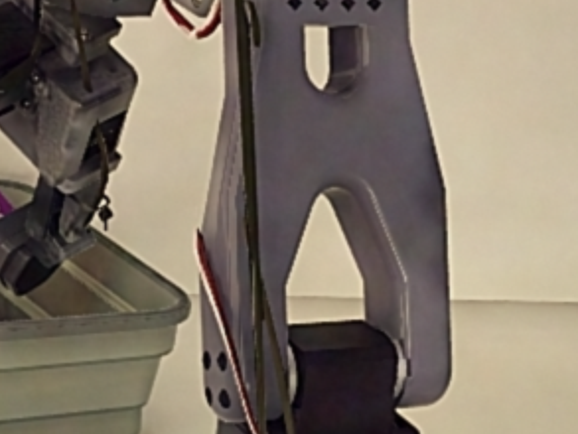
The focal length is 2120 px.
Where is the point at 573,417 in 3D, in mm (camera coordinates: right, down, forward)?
(124, 88, 933)

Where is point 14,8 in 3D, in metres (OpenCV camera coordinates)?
(-0.100, -0.076, 0.770)

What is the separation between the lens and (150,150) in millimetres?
984

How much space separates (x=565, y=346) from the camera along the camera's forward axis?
1.021 m

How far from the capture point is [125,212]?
989 millimetres

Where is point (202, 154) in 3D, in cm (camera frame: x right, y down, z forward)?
(-4.1, -2.9, 99.3)

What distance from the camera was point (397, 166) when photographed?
583 millimetres

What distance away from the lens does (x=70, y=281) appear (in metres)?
0.895

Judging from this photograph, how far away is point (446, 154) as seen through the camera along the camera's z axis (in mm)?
1035

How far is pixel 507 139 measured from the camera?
1043mm

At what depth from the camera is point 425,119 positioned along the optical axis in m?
0.588

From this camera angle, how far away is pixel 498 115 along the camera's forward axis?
1.037 meters

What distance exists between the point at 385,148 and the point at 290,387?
71 mm
